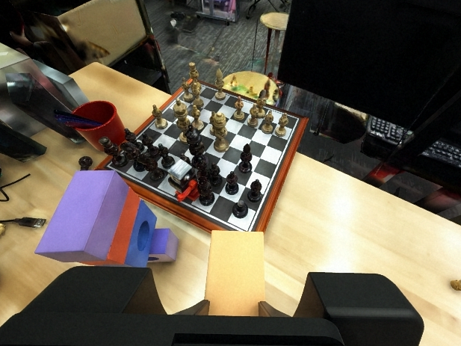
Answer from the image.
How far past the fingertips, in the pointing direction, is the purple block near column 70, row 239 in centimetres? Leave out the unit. 3.7
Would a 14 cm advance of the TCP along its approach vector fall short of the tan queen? Yes.
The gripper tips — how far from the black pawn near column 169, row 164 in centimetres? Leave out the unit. 34.3
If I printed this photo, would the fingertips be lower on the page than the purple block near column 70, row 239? Yes.
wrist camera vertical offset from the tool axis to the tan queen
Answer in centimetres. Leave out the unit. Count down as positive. -6.1
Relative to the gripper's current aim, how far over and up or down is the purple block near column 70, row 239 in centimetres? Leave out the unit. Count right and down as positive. -13.4, -2.1
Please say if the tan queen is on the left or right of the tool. left
